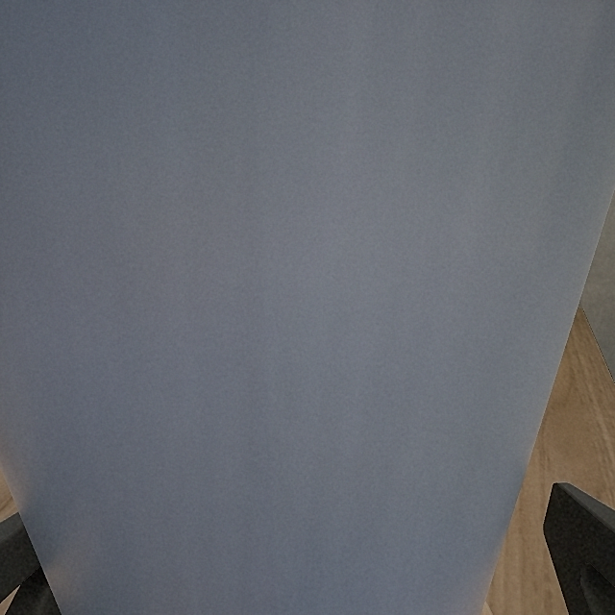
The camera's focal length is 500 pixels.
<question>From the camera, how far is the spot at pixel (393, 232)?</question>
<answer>About 1.3 in from the camera.</answer>
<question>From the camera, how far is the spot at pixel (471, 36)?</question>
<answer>About 1.1 in from the camera.</answer>
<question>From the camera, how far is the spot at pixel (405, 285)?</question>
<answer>About 1.3 in from the camera.</answer>
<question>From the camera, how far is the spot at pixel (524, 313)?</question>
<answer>About 1.6 in from the camera.</answer>
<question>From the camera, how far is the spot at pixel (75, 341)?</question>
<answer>About 1.4 in from the camera.</answer>
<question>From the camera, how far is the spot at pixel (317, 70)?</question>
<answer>About 1.0 in from the camera.</answer>
